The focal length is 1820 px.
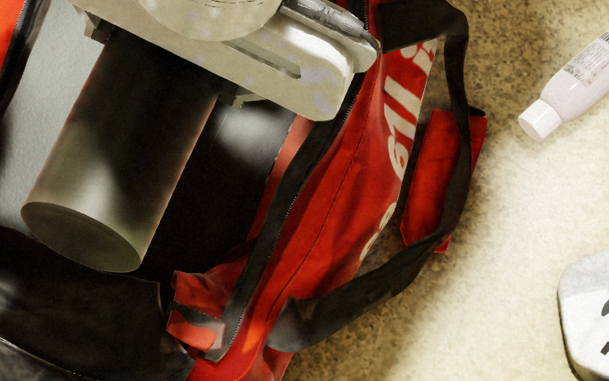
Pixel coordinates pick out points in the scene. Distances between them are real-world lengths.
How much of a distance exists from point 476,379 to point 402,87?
20.8 centimetres

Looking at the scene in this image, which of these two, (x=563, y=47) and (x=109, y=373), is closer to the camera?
(x=109, y=373)

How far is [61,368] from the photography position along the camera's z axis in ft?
3.662

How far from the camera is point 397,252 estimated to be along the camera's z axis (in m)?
1.235

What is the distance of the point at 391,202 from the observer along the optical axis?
48.97 inches

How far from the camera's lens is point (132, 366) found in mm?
1145

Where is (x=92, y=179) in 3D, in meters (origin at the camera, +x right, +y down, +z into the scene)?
(-0.117, -0.006, 1.005)

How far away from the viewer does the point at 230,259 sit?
4.082 feet

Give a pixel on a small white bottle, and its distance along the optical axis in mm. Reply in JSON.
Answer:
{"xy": [573, 101], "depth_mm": 1280}

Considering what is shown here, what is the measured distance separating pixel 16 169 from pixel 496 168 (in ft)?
1.116

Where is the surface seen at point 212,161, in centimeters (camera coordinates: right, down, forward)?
(-6.5, -2.1, 128.6)

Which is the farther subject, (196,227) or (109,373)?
(196,227)

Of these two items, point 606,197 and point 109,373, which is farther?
point 606,197

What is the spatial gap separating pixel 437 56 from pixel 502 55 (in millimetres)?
47

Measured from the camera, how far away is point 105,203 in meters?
1.002

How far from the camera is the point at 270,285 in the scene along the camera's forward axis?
1182 mm

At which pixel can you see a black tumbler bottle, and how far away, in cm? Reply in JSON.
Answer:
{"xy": [135, 161], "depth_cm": 101.6}

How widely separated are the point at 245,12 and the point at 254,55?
73 mm

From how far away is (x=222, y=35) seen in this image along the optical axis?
0.954 m
